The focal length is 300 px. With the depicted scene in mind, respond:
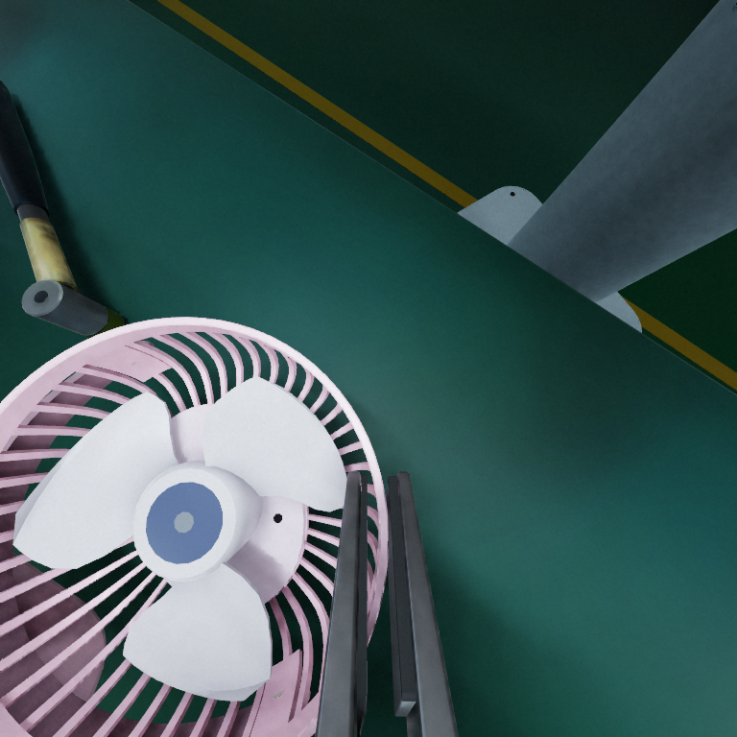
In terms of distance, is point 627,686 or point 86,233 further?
point 86,233

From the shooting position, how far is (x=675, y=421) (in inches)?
8.69

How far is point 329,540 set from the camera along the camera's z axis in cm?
14.4

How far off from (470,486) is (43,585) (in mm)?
239

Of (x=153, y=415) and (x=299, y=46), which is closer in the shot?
(x=153, y=415)

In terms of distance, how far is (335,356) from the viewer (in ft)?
0.727

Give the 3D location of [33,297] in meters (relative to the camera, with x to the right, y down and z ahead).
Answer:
(-0.194, -0.041, 0.173)

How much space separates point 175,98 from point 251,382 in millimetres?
297

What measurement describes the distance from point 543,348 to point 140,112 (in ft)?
1.264

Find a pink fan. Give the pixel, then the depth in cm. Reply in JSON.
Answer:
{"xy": [274, 460], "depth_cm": 13.1}

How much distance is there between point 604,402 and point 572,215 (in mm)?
251

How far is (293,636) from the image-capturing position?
0.190 m

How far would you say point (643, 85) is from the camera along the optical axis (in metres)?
1.228

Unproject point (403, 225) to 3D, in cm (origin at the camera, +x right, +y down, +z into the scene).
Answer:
(2.8, -11.6, 24.2)

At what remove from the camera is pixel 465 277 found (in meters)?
0.236

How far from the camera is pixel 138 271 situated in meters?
0.229

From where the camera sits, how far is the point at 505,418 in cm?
21.7

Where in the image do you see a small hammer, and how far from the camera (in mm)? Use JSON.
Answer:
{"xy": [49, 260], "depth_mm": 187}

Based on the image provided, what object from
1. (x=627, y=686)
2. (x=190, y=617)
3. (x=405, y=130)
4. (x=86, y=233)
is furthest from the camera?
(x=405, y=130)
